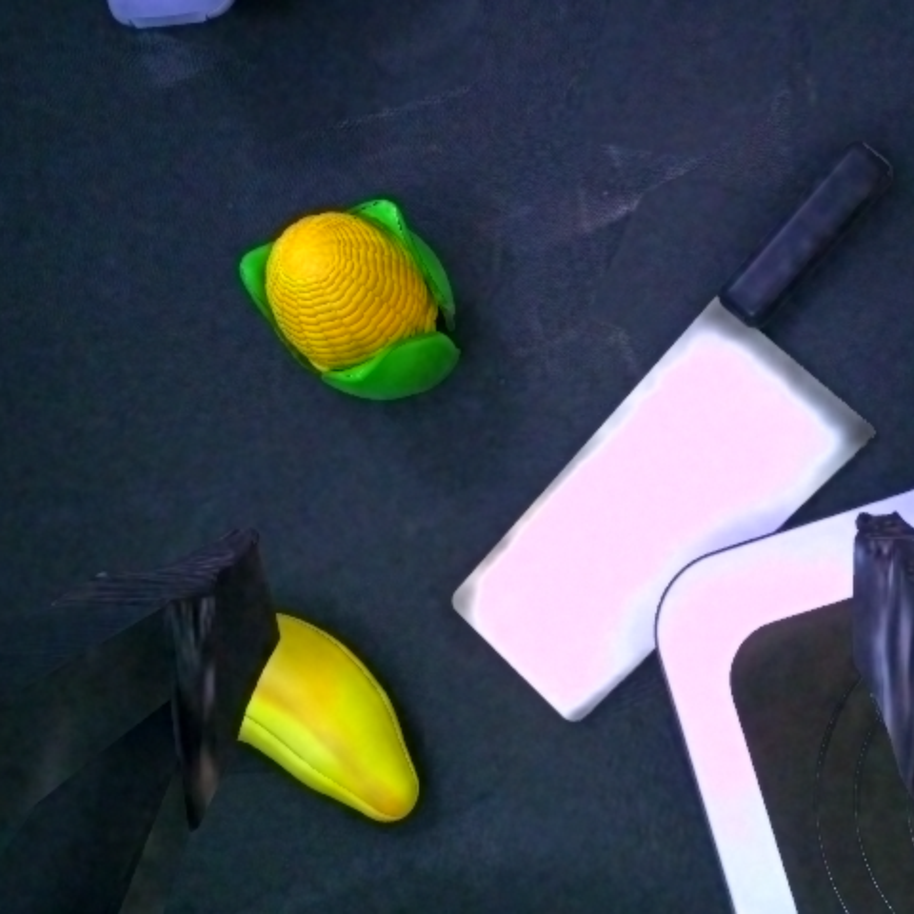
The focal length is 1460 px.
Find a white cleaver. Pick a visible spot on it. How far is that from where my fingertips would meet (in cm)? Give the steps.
Where the fingertips would meet: pixel (559, 553), depth ≈ 16.4 cm
White cleaver: pixel (715, 473), depth ≈ 38.8 cm
Forward = object depth - fingertip depth = 38.8 - 16.4 = 22.4 cm
Right of the fingertips ≈ 3.4 cm
Down from the fingertips ≈ -0.7 cm
Total distance = √(forward² + right² + down²) = √(22.4² + 3.4² + (-0.7)²) = 22.7 cm
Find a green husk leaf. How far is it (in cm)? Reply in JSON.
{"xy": [379, 208], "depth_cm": 37.0}
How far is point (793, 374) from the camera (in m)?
0.387
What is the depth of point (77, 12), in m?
0.478
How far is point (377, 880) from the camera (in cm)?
39.9
